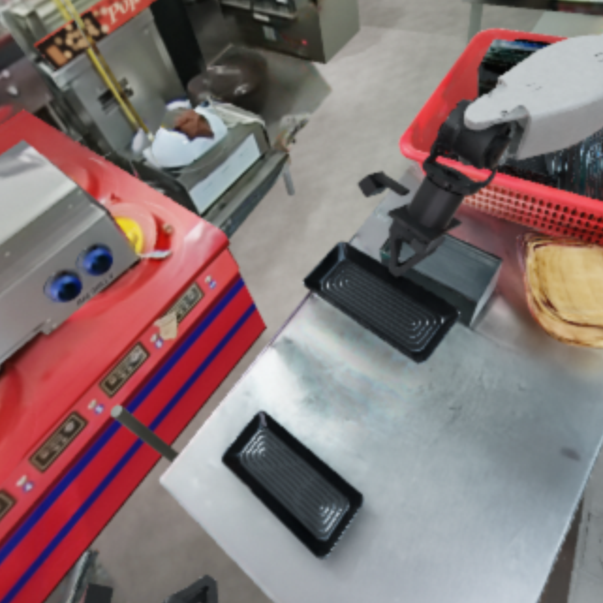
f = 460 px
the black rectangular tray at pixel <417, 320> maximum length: 8.3 in
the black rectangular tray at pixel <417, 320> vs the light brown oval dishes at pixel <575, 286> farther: the light brown oval dishes
